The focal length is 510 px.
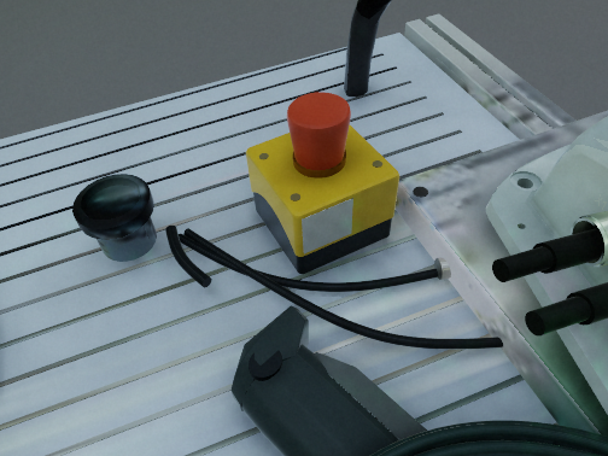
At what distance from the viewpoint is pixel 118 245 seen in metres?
0.33

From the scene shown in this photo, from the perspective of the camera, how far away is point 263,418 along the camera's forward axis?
24.1cm

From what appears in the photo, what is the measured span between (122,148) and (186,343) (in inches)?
8.30

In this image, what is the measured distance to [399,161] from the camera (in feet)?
1.35

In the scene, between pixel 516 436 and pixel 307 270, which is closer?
pixel 516 436

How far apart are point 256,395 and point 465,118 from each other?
308mm

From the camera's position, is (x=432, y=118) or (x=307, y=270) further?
(x=432, y=118)

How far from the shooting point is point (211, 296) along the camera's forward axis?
330mm

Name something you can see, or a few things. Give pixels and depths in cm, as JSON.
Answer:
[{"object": "enabling switch", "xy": [307, 399], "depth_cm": 23.8}, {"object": "emergency stop box", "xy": [308, 183], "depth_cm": 31.5}, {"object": "tied cable coil", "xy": [560, 444], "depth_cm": 21.8}]

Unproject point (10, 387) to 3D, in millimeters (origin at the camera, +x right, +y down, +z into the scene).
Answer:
(-176, 95, 289)

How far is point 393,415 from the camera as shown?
0.788 feet

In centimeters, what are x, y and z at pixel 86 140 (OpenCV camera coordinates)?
(-19.6, -7.8, 45.0)

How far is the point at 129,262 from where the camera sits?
35.2cm

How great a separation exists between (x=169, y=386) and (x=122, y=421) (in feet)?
0.10

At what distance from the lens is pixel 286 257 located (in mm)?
350

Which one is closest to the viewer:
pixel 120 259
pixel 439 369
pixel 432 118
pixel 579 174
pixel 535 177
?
pixel 579 174

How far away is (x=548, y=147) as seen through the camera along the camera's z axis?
370 mm

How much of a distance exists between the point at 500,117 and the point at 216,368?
12.39 inches
